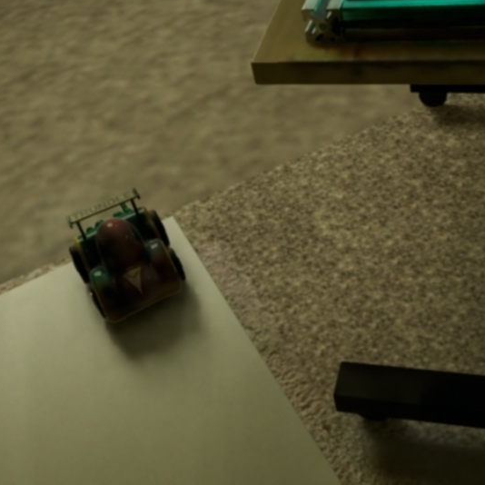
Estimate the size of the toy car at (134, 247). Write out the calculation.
True span ≈ 6.4 cm
Endpoints: (80, 275), (166, 232)
Span in the image = √((166 - 80)² + (275 - 232)²) = 96 px
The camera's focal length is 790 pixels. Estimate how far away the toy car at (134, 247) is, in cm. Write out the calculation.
Distance from the camera = focal length · true span / span in the image = 790 · 6.4 / 96 = 52.7 cm
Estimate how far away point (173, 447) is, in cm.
44.6
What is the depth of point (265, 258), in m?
1.580
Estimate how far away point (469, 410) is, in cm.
113.2
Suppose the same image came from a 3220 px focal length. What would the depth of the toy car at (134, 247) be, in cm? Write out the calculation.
Distance from the camera = focal length · true span / span in the image = 3220 · 6.4 / 96 = 214.7 cm
